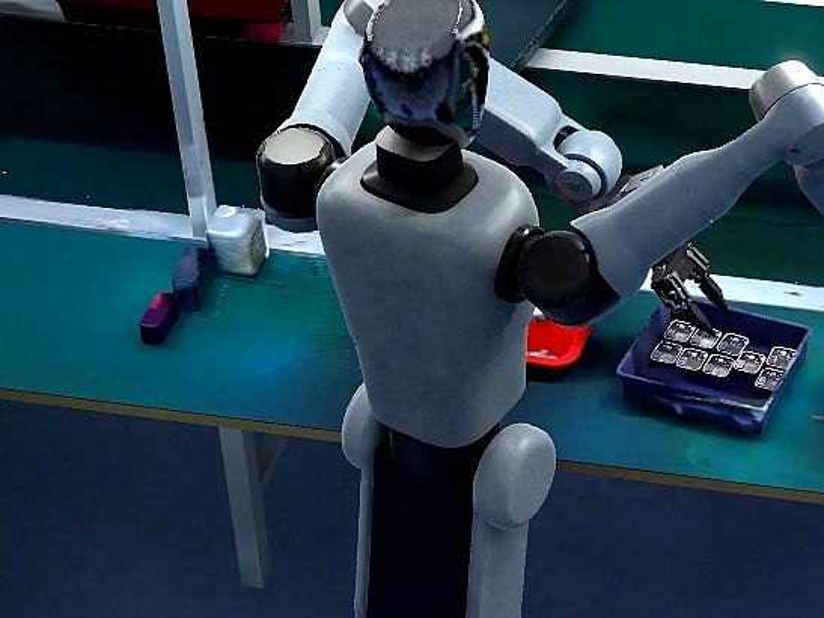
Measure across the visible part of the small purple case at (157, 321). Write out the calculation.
Real size ≈ 9.0 cm
Endpoints: (144, 343), (175, 293)
Apparent size = √((175 - 144)² + (343 - 293)²) = 59 px
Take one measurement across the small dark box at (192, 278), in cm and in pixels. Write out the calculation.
Real size ≈ 9.9 cm
Endpoints: (192, 247), (192, 312)
Apparent size = 312 - 247 = 65 px
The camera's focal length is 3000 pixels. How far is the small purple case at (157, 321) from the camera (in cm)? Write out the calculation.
Distance = focal length × real size / apparent size = 3000 × 9.0 / 59 = 457.6 cm
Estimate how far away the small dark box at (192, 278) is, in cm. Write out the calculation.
Distance = focal length × real size / apparent size = 3000 × 9.9 / 65 = 456.9 cm
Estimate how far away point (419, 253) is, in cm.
367.7
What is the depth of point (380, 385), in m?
3.895
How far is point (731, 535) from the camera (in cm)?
511.2
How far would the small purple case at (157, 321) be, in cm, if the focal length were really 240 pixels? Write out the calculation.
Distance = focal length × real size / apparent size = 240 × 9.0 / 59 = 36.6 cm
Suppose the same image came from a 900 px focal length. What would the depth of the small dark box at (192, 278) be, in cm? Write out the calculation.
Distance = focal length × real size / apparent size = 900 × 9.9 / 65 = 137.1 cm
